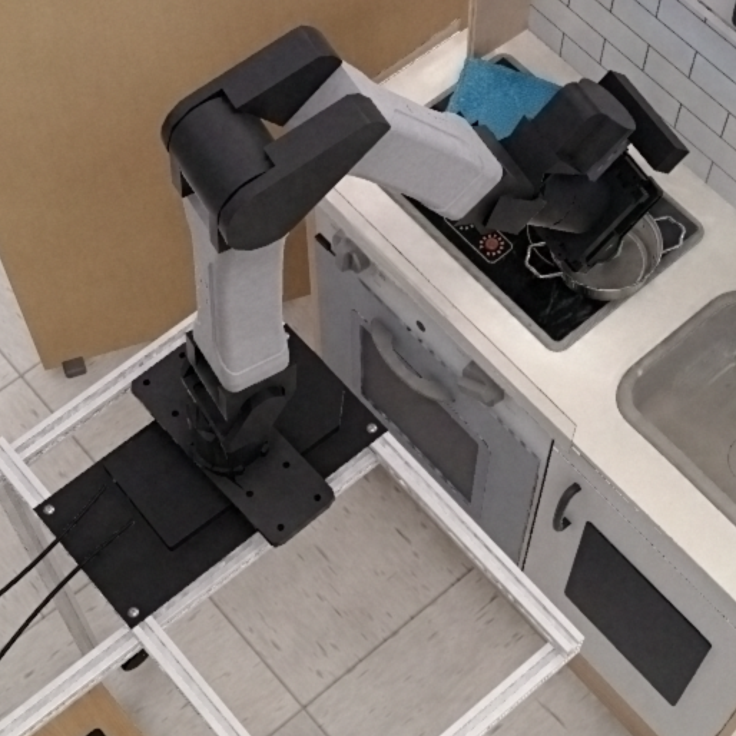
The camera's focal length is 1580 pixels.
Query: what is distance of the cabinet door at [680, 646] to the camera
I need it in feet.
Result: 4.8ft
Query: what is distance of the point at [420, 610] to the camera
I need it in feet.
Result: 6.5ft
Query: what is distance of the point at [206, 282] to the camera
I need it in feet.
Result: 3.6ft
